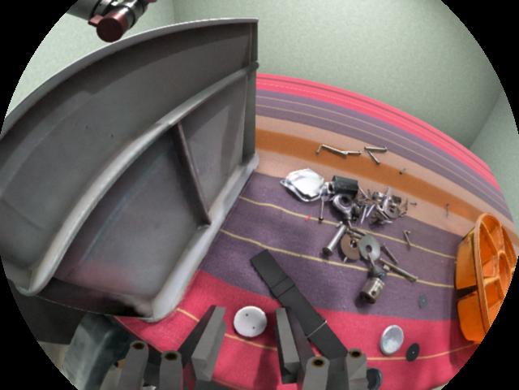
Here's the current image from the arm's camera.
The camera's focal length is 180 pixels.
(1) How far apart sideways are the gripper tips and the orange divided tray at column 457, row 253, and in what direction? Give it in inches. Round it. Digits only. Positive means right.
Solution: 11
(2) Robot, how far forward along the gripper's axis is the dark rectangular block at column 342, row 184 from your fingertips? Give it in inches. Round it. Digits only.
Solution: 2
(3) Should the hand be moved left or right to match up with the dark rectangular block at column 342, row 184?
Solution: right
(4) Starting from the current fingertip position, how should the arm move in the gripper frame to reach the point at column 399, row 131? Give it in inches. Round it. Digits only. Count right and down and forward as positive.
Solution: (13, -10, 7)
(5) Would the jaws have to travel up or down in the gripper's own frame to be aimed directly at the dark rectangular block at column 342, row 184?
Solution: up
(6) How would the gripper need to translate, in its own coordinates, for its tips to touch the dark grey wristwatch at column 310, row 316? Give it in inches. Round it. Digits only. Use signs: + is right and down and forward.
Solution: (2, 0, 0)
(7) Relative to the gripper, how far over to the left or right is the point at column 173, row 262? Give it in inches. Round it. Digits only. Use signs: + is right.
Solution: -3
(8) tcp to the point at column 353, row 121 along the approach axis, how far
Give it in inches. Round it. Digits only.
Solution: 7
